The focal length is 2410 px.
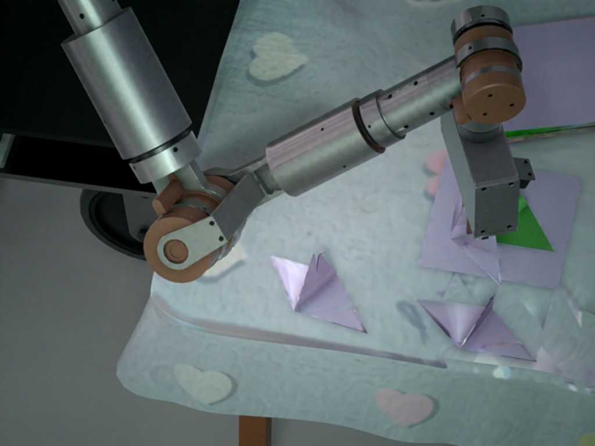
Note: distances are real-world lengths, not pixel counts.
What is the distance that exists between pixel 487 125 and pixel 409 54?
0.45m

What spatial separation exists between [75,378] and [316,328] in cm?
64.4

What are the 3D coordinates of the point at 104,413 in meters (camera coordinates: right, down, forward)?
(-0.243, 0.241, 3.045)

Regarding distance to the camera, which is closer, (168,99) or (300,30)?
(168,99)

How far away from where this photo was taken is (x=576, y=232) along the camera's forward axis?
2.58 m

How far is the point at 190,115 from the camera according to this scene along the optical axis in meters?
2.83

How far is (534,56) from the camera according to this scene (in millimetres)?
2704

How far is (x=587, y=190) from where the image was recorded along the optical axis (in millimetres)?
2606

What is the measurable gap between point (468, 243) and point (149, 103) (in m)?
0.42

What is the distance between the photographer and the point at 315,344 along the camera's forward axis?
8.230ft

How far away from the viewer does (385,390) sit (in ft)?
8.34

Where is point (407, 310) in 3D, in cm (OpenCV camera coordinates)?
(11.5, 9.2, 252.6)

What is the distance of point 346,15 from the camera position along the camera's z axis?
9.086ft

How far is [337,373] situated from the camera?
254.0 cm

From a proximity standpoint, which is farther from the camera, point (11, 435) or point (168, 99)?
point (11, 435)

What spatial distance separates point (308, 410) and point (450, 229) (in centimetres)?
25.0

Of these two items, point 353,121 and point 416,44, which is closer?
point 353,121
